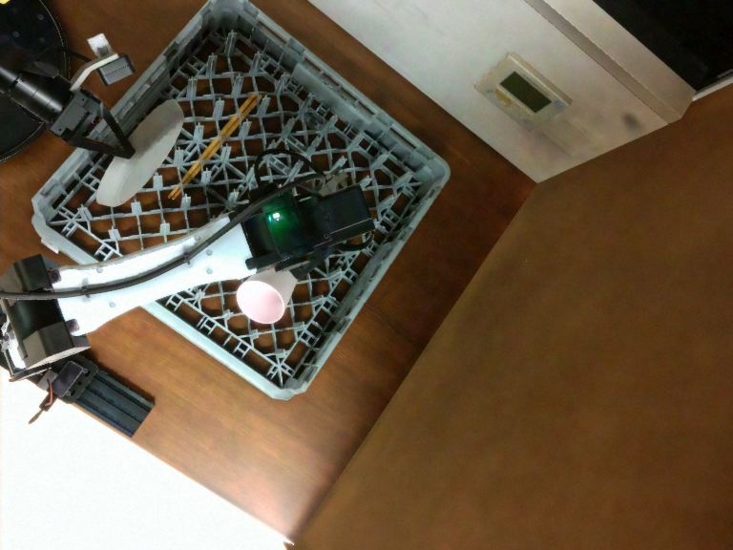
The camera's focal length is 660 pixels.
From the camera, pixel column 182, row 193 is more distant than the oval plate located at column 149, row 153 by 6.8 inches.
Measured in 3D, the distance from pixel column 178, row 68 to the grey dishwasher rack located at column 387, row 143 is 15.1 inches.
Judging by eye, the grey dishwasher rack located at column 387, row 143 is 48.0 inches from the camera.
